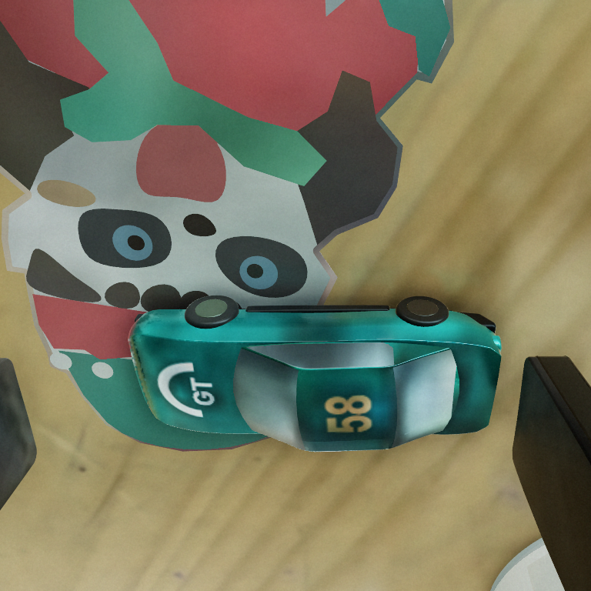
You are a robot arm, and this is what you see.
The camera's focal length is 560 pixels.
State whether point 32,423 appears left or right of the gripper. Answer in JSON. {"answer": "left"}
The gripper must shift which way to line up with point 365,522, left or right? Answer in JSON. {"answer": "right"}
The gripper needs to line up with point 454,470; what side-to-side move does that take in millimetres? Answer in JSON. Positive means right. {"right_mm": 39}
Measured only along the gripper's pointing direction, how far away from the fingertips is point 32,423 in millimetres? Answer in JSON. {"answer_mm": 13}
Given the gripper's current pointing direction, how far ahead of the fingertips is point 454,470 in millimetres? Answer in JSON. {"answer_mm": 14}
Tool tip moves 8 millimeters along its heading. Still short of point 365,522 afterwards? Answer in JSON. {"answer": true}
